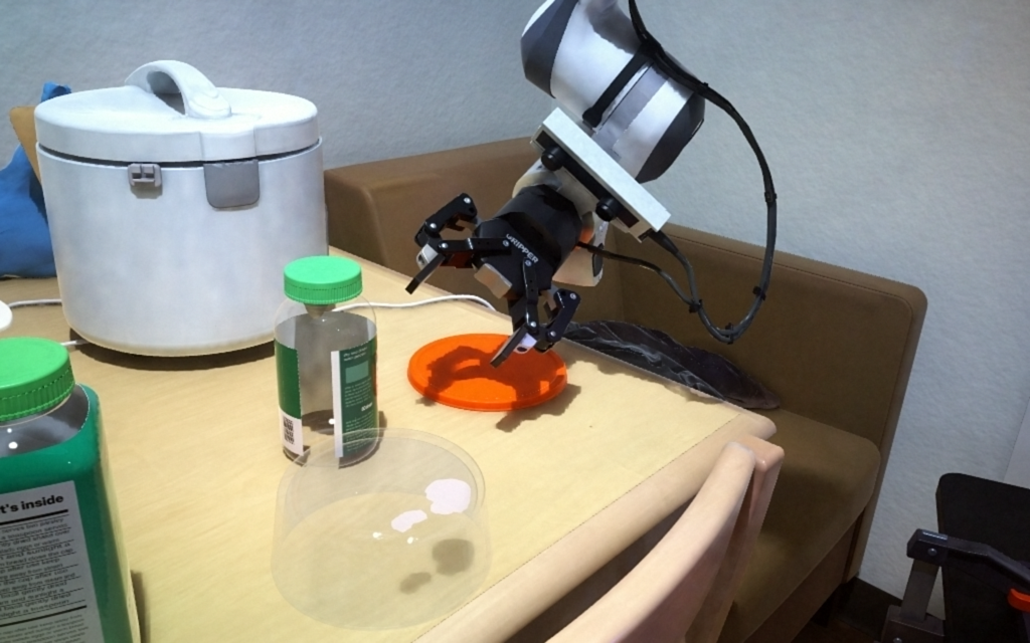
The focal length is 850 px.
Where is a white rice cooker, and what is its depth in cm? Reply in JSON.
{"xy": [160, 246], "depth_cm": 76.4}
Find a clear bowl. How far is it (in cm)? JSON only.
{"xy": [400, 556], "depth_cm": 50.8}
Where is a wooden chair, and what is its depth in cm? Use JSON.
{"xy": [706, 553], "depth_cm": 45.0}
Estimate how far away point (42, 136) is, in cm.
76.5
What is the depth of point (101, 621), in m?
0.43
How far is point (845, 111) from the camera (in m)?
1.42
